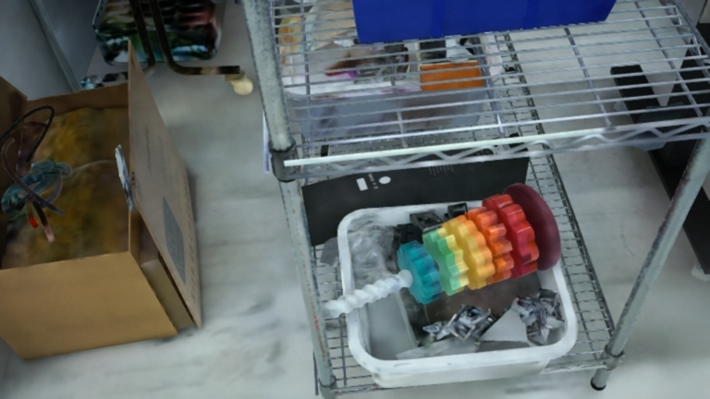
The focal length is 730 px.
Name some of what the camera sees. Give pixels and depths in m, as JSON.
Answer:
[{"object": "stacking gear", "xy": [420, 267], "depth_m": 1.128}]

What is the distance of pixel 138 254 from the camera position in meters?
1.298

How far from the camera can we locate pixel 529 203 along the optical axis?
1.188 m

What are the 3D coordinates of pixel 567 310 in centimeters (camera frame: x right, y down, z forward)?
(34.0, 17.8, 116.9)

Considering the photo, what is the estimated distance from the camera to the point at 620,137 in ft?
2.701

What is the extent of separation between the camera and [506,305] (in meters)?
1.246

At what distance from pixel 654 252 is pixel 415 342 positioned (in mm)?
401

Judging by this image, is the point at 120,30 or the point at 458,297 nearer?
the point at 458,297

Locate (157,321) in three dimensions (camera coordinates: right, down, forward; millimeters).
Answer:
(-389, 241, 1438)

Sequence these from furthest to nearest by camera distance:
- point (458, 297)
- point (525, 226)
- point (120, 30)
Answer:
point (120, 30), point (458, 297), point (525, 226)

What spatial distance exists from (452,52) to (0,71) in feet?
3.124

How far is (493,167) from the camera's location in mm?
1422

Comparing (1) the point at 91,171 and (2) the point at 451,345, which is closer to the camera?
(2) the point at 451,345

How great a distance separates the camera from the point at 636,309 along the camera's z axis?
1.141 metres

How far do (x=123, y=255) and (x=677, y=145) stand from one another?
1.139 meters

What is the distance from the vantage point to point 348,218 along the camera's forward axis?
1.311 metres

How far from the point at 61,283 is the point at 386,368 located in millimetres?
602

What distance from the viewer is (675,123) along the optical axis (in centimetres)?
80.8
